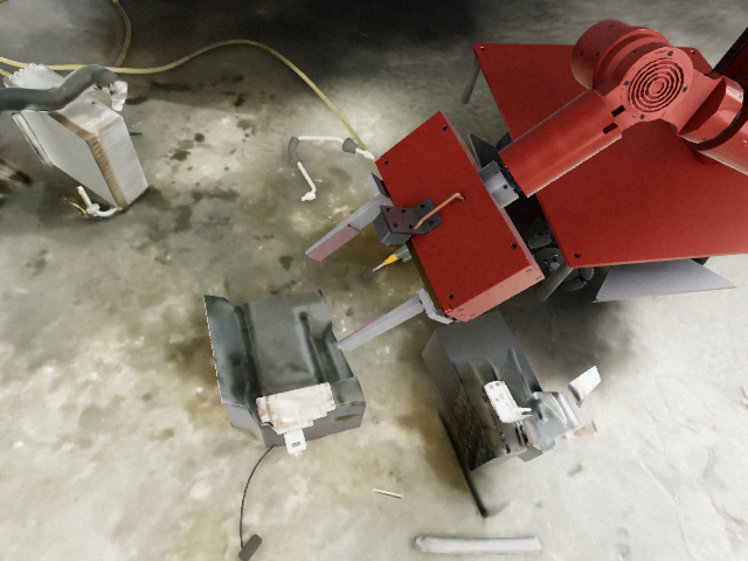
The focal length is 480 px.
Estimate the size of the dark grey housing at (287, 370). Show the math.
Actual span ≈ 25.9 cm
Edges: (275, 296), (301, 449)
Span in the image = √((301 − 275)² + (449 − 296)²) = 155 px
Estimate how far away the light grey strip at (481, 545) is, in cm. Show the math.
Actual span ≈ 20.4 cm
Edges: (415, 545), (541, 545)
Span in the image = 541 − 415 = 126 px
Distance = focal length × actual span ÷ span in the image = 480 × 20.4 ÷ 126 = 77.7 cm
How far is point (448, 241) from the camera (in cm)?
38.2
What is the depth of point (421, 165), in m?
0.412
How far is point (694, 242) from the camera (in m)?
0.808
